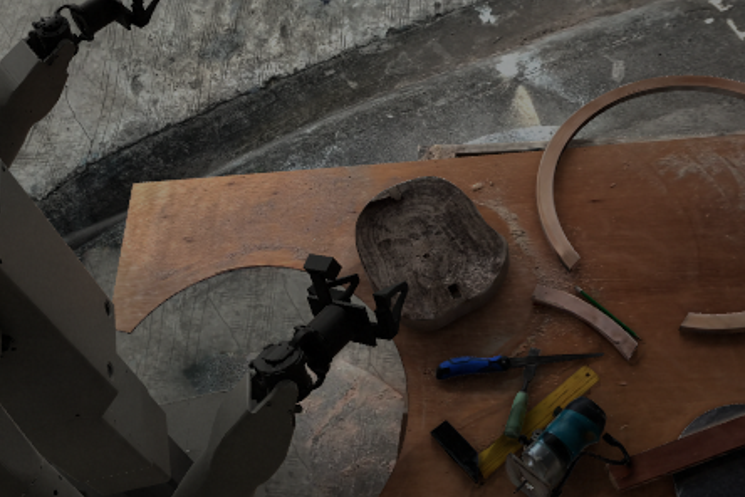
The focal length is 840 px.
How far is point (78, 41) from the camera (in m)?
1.62
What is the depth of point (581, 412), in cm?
143.2
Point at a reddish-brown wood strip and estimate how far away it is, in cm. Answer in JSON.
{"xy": [734, 434], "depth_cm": 141.3}
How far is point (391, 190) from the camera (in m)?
1.73
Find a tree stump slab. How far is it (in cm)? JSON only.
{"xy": [450, 235], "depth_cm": 165.1}
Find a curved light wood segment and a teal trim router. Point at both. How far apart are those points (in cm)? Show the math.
Curved light wood segment: pixel (571, 308), depth ≈ 158.4 cm
Teal trim router: pixel (539, 454), depth ≈ 139.9 cm
Offset across the image ≈ 26.2 cm
Depth offset = 158.4 - 139.9 = 18.5 cm
Straight-line distance = √(offset across the image² + depth offset²) = √(26.2² + 18.5²) = 32.1 cm
